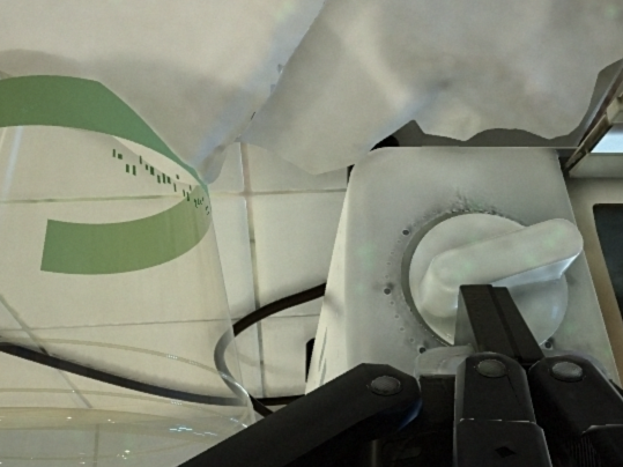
The spot at (276, 458) or the spot at (364, 175): which one is nearer the camera?
=> The spot at (276, 458)
i need the depth for the spot at (620, 281)
(in millimetres)
=> 294 millimeters
Looking at this photo, what's the depth of the spot at (356, 288), in millimetres?
=> 182 millimeters
Between the spot at (275, 302) and the spot at (38, 10), which is further from where the shot was taken?
=> The spot at (275, 302)
Estimate the distance between the camera and the spot at (565, 436). (in millimetres)
=> 106 millimeters
Please determine how far apart the spot at (275, 302) and the spot at (38, 10) are. (in millimetres)
=> 198 millimeters
